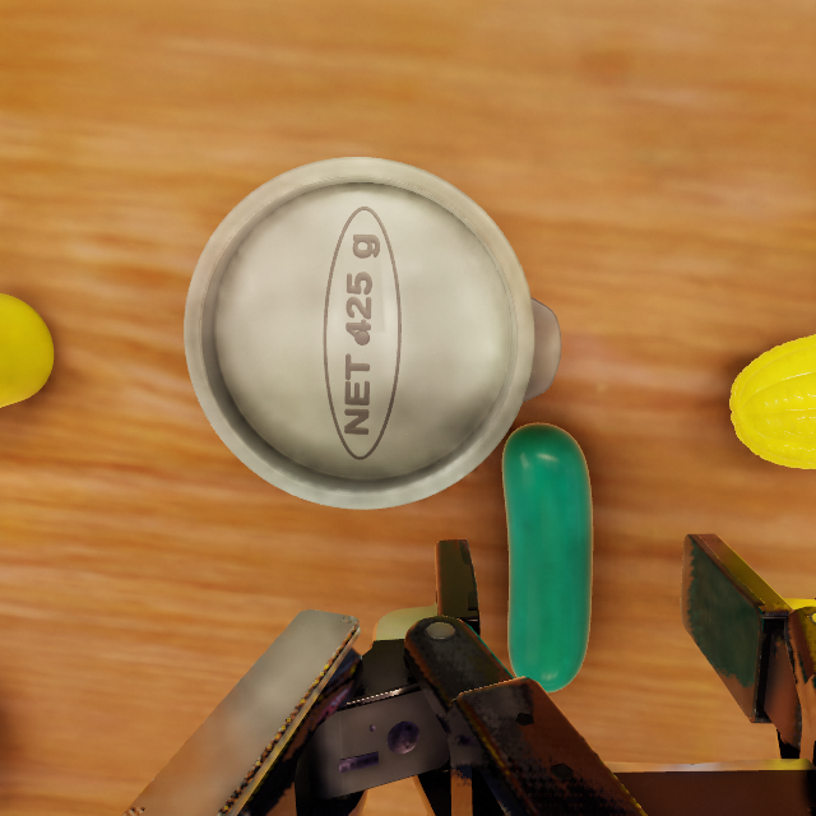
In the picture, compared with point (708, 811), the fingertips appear higher.
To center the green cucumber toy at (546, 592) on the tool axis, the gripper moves 0.3 cm to the left and 1.3 cm down.
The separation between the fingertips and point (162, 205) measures 13.6 cm.
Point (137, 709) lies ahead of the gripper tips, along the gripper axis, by 3.7 cm.
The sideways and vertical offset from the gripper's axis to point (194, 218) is 9.3 cm to the left and 7.9 cm up.
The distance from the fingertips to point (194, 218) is 12.8 cm.
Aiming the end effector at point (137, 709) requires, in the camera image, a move down.
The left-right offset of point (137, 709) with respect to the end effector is 11.9 cm to the left.
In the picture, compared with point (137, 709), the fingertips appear higher.
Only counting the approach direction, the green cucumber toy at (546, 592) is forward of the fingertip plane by 1.5 cm.
